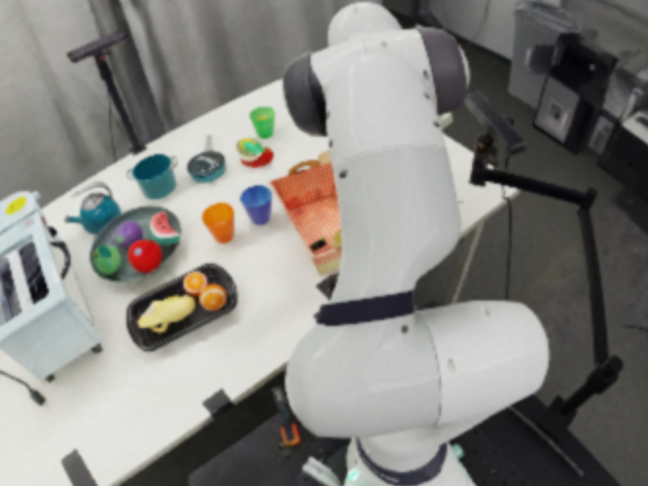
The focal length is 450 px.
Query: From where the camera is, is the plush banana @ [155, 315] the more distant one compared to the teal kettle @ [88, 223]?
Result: No.
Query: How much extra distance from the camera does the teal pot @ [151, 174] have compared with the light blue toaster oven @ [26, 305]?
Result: 486 mm.
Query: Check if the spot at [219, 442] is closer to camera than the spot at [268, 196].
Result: No.
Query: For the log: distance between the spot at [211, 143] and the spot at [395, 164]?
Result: 1104 mm.
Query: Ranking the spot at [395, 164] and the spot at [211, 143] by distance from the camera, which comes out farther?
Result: The spot at [211, 143].
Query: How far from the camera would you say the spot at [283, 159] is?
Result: 1288 mm.
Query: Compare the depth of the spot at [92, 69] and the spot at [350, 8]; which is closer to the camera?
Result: The spot at [350, 8].
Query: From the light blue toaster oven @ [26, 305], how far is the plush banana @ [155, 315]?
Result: 277 mm.
